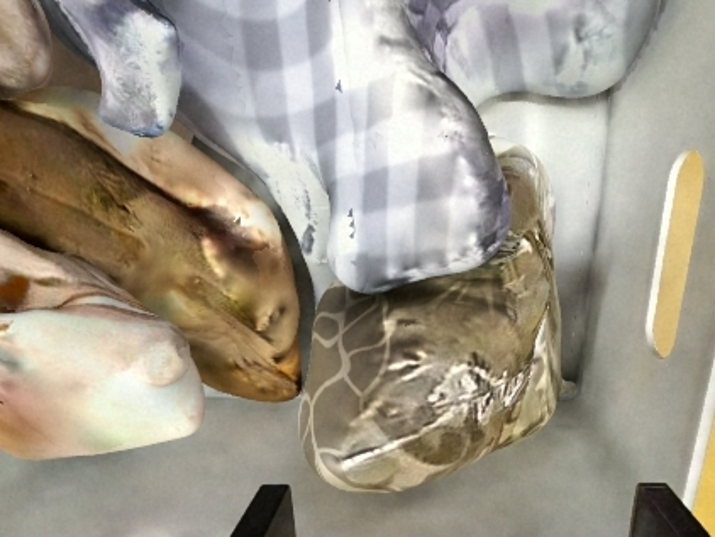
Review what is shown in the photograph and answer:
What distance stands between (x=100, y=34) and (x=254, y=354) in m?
0.190

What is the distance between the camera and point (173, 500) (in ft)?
0.936

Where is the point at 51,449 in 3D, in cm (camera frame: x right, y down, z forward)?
(-13.5, 8.5, 23.2)

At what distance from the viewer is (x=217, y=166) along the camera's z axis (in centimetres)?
30.3

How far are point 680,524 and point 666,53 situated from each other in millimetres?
237

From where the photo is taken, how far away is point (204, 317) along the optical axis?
11.73 inches

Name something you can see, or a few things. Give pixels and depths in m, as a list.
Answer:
- checkered lavender cloth (404, 175): 0.228 m

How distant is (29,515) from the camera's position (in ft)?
0.939

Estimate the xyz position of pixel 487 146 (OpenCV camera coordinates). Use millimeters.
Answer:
(58, -50, 213)

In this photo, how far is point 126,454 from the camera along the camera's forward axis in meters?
0.337

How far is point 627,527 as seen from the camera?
22.0 cm

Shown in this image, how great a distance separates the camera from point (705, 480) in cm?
34.8

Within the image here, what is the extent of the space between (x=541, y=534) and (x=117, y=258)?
9.74 inches

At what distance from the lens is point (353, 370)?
24.7 centimetres

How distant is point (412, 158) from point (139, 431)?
0.570 ft
